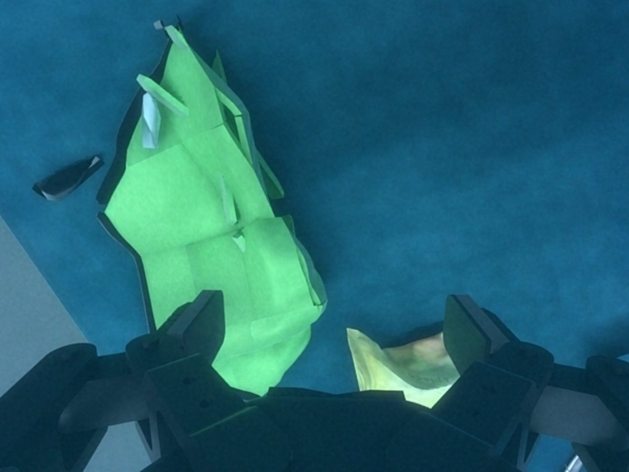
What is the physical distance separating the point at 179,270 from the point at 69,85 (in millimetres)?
128

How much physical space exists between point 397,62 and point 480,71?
0.154 ft

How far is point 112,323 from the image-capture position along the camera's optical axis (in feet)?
0.879

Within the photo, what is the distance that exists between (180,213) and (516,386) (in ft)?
0.640

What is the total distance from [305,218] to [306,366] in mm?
107

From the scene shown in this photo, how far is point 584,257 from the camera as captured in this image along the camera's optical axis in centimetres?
24.2

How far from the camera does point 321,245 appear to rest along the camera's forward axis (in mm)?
247

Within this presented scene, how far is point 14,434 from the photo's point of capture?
7.2 centimetres

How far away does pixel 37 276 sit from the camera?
105.4cm

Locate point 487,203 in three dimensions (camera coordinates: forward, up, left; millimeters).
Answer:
(236, 20, -107)

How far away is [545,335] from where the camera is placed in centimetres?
25.6

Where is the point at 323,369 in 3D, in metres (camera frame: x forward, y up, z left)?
(0.270, -0.094, -0.006)

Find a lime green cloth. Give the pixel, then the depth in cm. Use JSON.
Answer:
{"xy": [163, 200], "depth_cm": 22.0}

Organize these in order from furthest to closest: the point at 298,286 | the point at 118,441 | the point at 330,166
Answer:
the point at 118,441, the point at 330,166, the point at 298,286

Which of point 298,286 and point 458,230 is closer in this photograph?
point 298,286

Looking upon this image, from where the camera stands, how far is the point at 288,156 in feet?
0.765

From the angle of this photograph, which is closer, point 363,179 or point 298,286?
point 298,286

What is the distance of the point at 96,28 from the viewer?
0.219m
